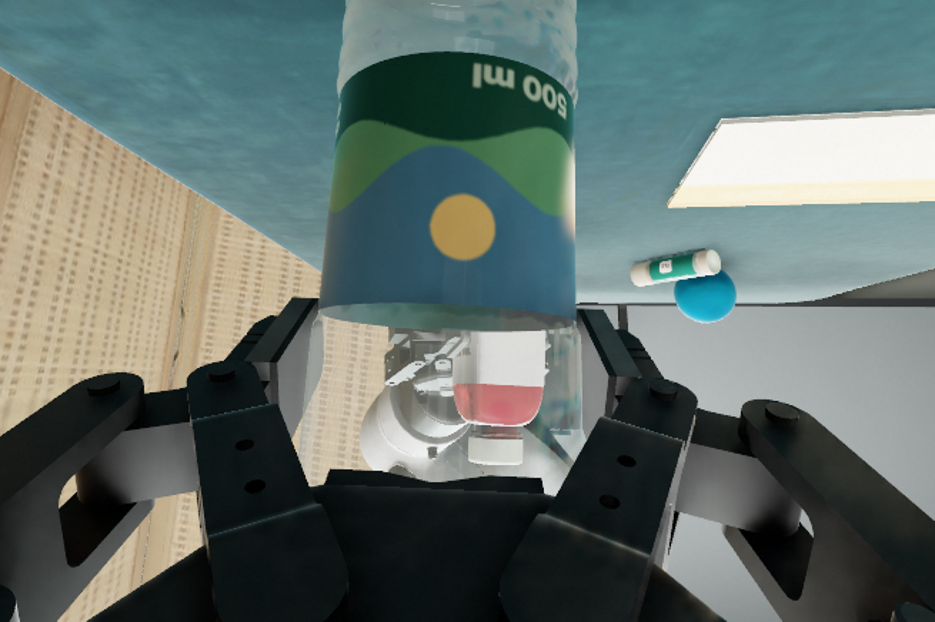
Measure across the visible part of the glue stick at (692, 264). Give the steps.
Real span ≈ 7.2 cm
Endpoints: (649, 271), (720, 260)
Span in the image = √((720 − 649)² + (271 − 260)²) = 72 px
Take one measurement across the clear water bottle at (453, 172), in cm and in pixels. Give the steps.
Real span ≈ 5.8 cm
Endpoints: (332, 167), (575, 177)
Span in the image = √((575 − 332)² + (177 − 167)²) = 243 px
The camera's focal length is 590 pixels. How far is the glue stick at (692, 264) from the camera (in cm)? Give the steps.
Depth = focal length × real span / span in the image = 590 × 7.2 / 72 = 59.0 cm
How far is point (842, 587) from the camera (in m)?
0.078
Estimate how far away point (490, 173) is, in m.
0.127
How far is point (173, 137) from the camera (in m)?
0.347
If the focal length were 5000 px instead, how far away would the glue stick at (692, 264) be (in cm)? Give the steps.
Depth = focal length × real span / span in the image = 5000 × 7.2 / 72 = 500.0 cm
